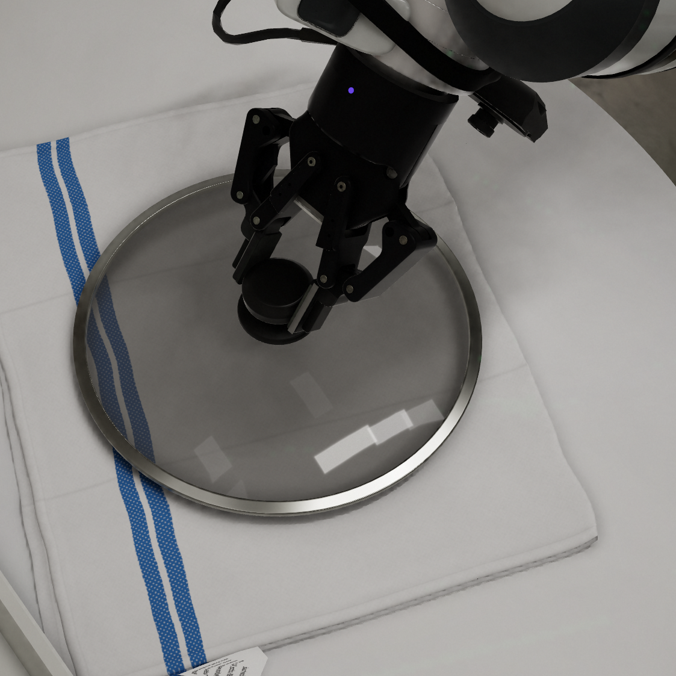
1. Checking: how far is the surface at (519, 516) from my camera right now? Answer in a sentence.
In this image, the depth of the surface at (519, 516) is roughly 0.751 metres.
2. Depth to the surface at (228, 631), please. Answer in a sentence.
The z-distance from the camera to the surface at (228, 631) is 0.703 metres.
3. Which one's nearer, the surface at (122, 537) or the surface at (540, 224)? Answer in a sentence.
Measured from the camera, the closer of the surface at (122, 537) and the surface at (540, 224) is the surface at (122, 537).
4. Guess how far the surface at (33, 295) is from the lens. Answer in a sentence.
The camera sees the surface at (33, 295) at a depth of 0.817 metres.
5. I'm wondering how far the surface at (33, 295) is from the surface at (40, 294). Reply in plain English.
Straight-line distance, the surface at (40, 294) to the surface at (33, 295): 0.004 metres.
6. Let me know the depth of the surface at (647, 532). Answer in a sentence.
In camera coordinates, the surface at (647, 532) has a depth of 0.754 metres.
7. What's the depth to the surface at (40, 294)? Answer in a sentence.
The depth at the surface at (40, 294) is 0.818 metres.
